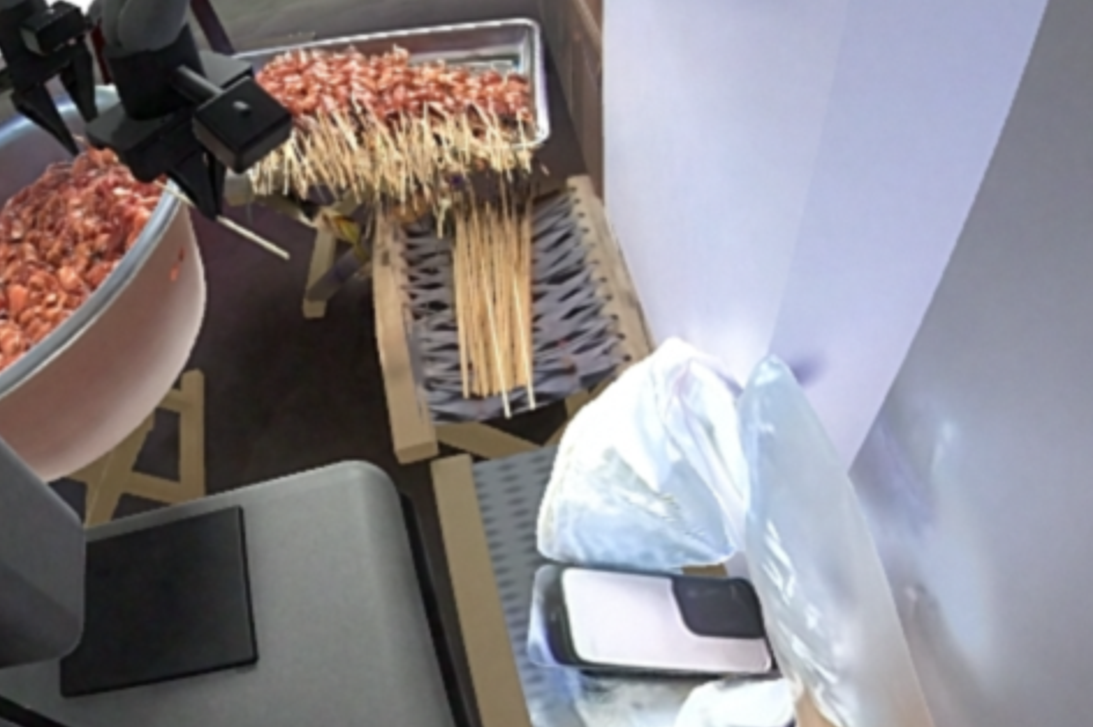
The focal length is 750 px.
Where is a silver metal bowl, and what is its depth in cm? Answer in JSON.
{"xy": [112, 383], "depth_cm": 54.8}
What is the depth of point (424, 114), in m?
0.746
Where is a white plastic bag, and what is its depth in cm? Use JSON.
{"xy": [658, 448], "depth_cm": 47.3}
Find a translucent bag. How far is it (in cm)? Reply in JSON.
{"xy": [823, 568], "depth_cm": 31.9}
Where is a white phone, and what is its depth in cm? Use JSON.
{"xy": [559, 633], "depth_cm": 49.7}
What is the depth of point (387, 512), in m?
0.626
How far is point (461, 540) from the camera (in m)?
0.552
